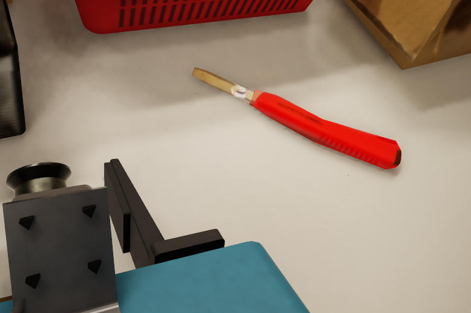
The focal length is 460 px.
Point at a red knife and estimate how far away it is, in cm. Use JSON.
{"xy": [292, 116], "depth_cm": 31.3}
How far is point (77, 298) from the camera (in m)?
0.129
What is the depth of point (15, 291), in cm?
12.2
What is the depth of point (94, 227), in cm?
13.0
